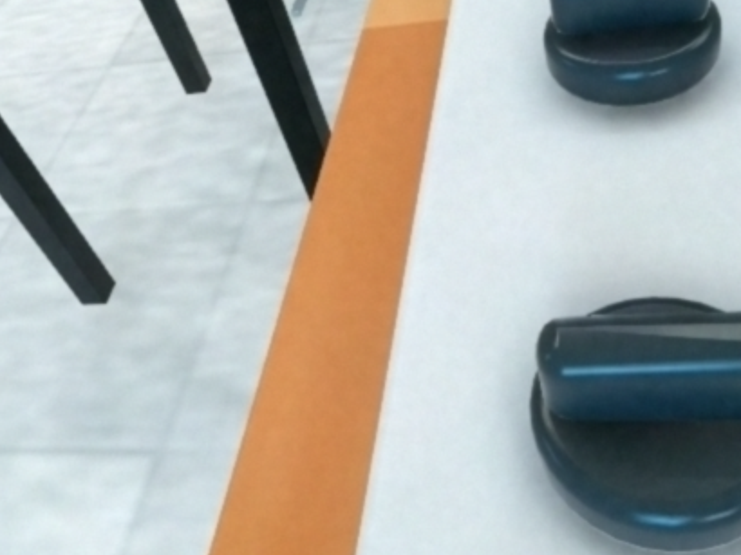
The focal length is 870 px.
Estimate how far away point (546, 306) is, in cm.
12.3
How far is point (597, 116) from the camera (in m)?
0.15
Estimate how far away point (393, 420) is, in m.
0.12
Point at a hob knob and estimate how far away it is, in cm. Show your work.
Location: (624, 449)
Opposite edges: (667, 296), (667, 553)
Apparent span = 553 - 296 = 257 px
True span ≈ 3.0 cm
Depth = focal length × true span / apparent span = 870 × 3.0 / 257 = 10.2 cm
